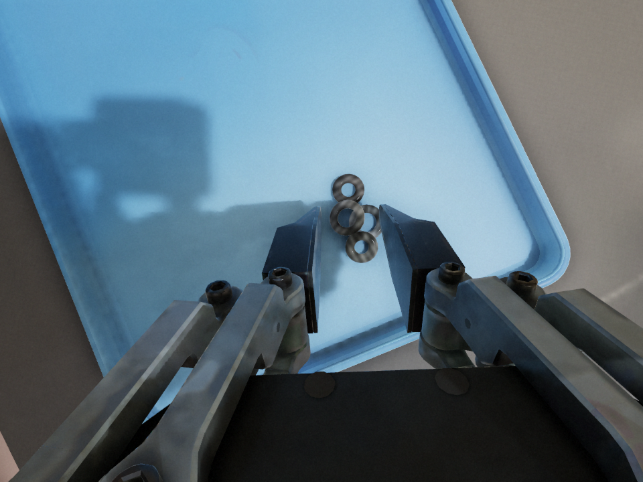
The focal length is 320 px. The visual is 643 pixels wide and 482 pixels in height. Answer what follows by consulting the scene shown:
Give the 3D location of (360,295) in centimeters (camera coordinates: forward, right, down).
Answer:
(14.7, 1.8, 2.5)

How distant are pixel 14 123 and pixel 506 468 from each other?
0.213 meters

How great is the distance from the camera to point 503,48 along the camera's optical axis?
15.0 cm

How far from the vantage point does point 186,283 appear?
5.98 inches

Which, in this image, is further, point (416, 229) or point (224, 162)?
point (224, 162)

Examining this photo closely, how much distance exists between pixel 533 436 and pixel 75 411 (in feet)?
0.183

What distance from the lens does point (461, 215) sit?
14.6cm

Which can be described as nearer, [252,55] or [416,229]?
[416,229]

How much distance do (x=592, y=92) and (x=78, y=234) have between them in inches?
9.79

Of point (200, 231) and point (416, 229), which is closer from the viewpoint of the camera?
point (416, 229)

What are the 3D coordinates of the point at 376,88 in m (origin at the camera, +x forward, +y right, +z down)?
(0.150, 0.025, -0.071)

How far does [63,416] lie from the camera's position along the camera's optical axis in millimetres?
156

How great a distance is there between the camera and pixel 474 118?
14.6 cm

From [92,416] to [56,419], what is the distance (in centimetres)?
16.8

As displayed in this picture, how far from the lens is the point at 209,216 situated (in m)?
0.152

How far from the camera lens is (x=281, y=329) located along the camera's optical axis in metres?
0.064

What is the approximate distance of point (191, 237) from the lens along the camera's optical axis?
15.2 cm
